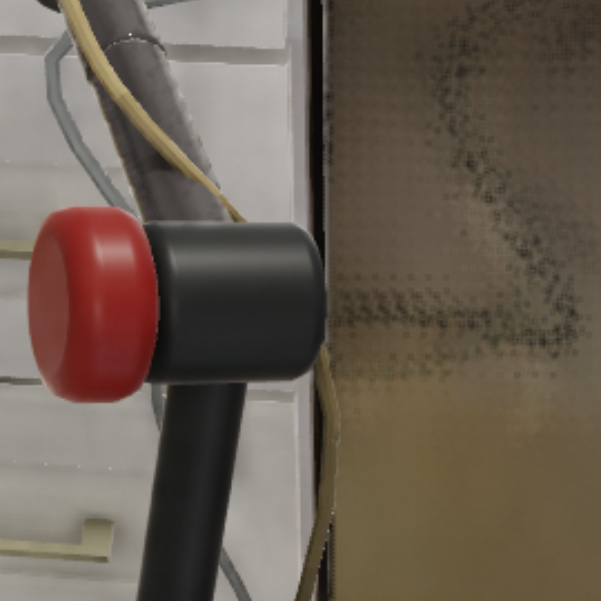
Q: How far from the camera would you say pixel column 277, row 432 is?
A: around 1.63 meters
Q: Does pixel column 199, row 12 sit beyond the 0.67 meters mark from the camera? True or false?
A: true
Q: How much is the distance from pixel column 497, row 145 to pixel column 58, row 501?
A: around 0.42 meters
